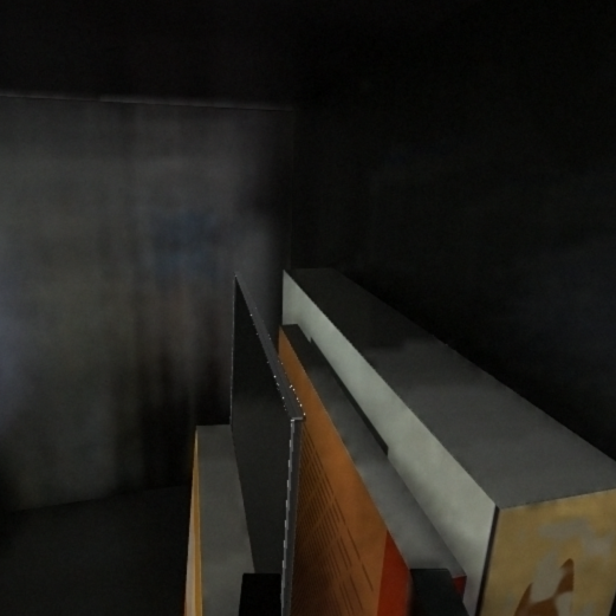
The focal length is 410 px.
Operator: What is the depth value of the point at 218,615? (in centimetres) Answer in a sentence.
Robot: The camera sees the point at 218,615 at a depth of 10 centimetres.
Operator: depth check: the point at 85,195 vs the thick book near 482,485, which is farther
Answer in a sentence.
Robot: Between the point at 85,195 and the thick book near 482,485, the one lying at greater depth is the point at 85,195.
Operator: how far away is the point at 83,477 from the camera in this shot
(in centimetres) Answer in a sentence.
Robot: The point at 83,477 has a depth from the camera of 36 centimetres.
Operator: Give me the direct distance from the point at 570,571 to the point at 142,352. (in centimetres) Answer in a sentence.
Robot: Measured in 3D, the distance from the point at 570,571 to the point at 142,352 is 32 centimetres.
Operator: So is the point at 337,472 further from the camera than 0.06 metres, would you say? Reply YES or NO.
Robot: YES
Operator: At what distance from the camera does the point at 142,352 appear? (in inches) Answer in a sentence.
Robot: Looking through the camera, the point at 142,352 is about 13 inches away.
